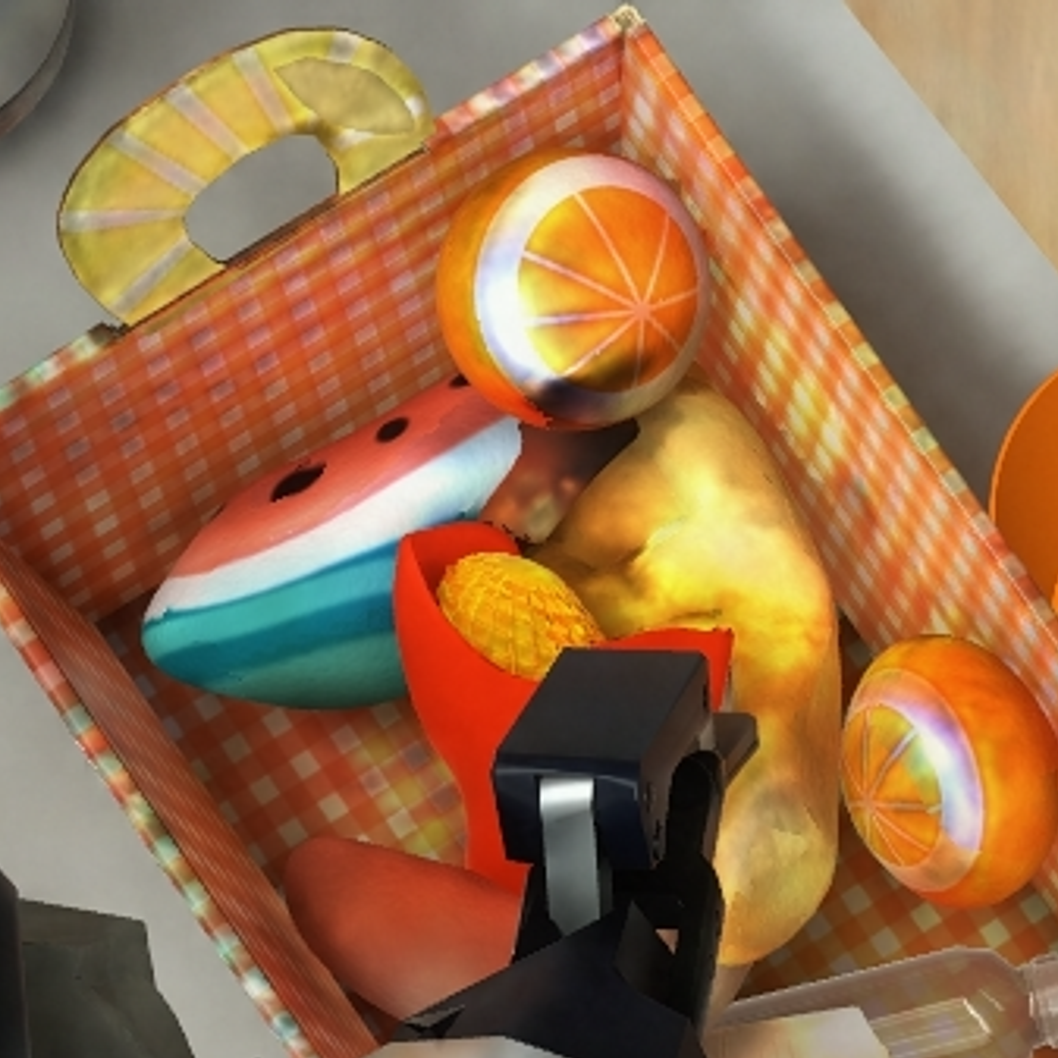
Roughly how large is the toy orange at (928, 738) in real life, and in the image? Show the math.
Physical span ≈ 5.6 cm
Edge pixels: (875, 658), (1026, 884)
Apparent span = √((1026 - 875)² + (884 - 658)²) = 272 px
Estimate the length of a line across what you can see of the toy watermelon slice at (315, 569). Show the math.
Physical span ≈ 6.8 cm
Edge pixels: (254, 702), (388, 411)
Apparent span = √((388 - 254)² + (702 - 411)²) = 320 px
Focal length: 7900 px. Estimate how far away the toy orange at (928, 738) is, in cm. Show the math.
Distance from the camera = focal length × physical span / apparent span = 7900 × 5.6 / 272 = 162.6 cm
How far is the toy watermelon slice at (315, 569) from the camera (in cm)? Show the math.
Distance from the camera = focal length × physical span / apparent span = 7900 × 6.8 / 320 = 167.9 cm
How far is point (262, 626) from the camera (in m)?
1.602
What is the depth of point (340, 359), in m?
1.632
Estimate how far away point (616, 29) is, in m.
1.598
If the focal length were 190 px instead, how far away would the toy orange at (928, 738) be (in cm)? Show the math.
Distance from the camera = focal length × physical span / apparent span = 190 × 5.6 / 272 = 3.9 cm
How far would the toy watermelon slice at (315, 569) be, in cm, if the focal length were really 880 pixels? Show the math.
Distance from the camera = focal length × physical span / apparent span = 880 × 6.8 / 320 = 18.7 cm
